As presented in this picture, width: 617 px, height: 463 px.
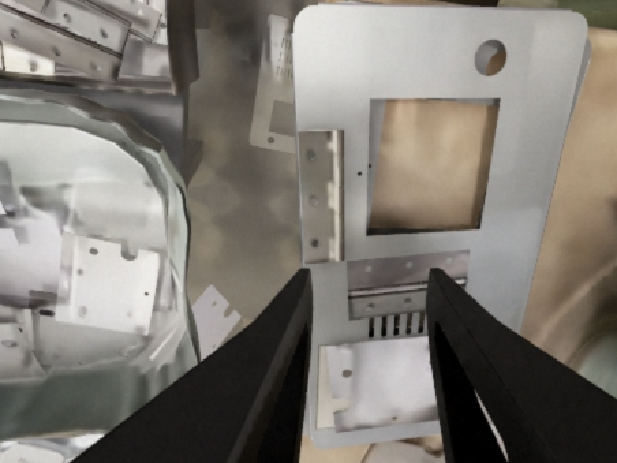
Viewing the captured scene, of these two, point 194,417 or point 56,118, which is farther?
point 56,118

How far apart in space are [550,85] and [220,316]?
1.176 ft

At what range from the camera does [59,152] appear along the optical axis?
1.137ft

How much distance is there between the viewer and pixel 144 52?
352mm

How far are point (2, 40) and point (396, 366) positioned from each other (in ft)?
1.07

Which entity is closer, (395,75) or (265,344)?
(265,344)

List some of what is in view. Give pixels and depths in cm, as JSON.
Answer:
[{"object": "silver perforated panel", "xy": [444, 47], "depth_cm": 19.5}, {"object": "square plate", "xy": [395, 372], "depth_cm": 26.9}, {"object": "folded hinge", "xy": [328, 167], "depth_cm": 21.2}]

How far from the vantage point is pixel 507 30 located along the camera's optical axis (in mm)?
193

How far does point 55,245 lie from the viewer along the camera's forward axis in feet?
1.24

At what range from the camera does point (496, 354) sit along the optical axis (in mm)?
70

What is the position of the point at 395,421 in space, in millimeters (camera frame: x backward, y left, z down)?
(-288, -60, 131)

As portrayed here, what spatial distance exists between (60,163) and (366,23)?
26.8 cm

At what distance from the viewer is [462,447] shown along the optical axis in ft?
0.30

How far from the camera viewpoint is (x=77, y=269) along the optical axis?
367 millimetres

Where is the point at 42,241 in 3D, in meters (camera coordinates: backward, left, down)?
(-0.375, 0.213, 0.008)

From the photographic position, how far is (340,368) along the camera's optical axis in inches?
10.41

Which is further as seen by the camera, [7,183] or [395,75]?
[7,183]

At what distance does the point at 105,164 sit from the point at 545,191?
0.31 m
